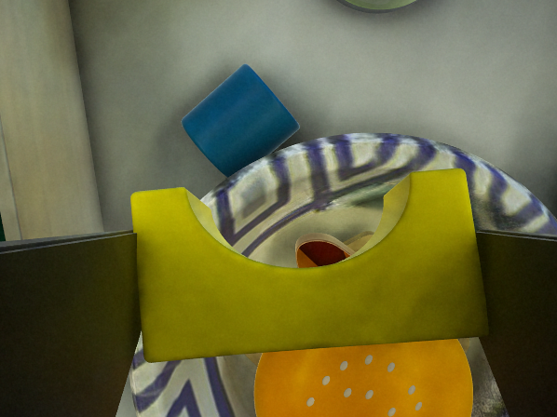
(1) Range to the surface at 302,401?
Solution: Approx. 167 millimeters.
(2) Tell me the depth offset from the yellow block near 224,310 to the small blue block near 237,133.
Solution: Approx. 77 millimeters.
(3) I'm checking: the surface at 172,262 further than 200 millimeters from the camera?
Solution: Nope.
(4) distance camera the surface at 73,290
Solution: Approx. 67 millimeters.
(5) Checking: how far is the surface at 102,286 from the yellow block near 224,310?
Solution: Approx. 23 millimeters.
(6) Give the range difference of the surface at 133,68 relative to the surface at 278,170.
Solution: Approx. 34 millimeters.
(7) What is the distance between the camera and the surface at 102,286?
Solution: Approx. 77 millimeters.
